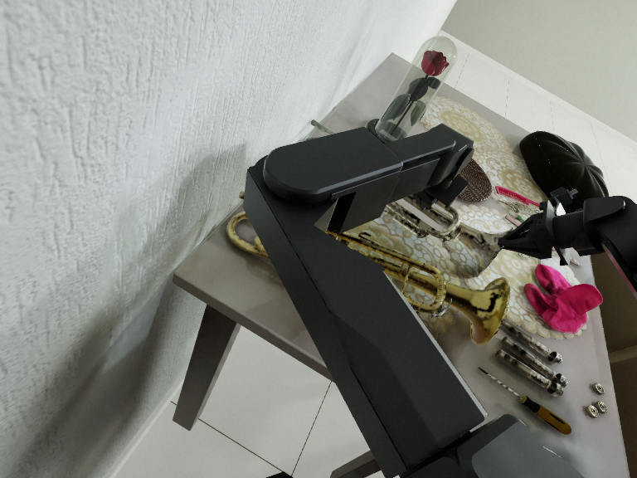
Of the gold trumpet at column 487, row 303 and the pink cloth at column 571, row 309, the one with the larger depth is the pink cloth.
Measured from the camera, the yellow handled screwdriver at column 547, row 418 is 62.3 cm away.
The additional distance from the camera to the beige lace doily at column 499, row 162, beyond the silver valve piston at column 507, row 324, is 47.4 cm.
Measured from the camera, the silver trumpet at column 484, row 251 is 75.5 cm away.
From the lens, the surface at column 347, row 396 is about 34.7 cm away.
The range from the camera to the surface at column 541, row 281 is 86.6 cm.
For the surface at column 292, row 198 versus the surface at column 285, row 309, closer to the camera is the surface at column 292, row 198.
